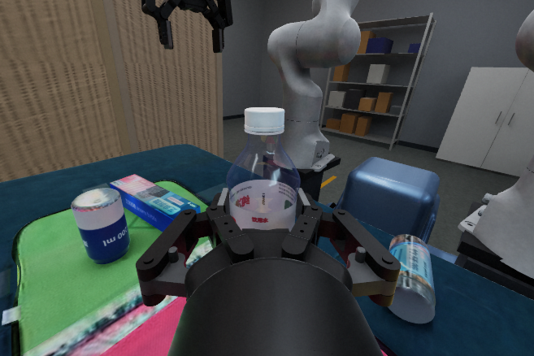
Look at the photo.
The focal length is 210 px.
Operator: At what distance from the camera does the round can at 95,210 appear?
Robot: ~27.5 cm
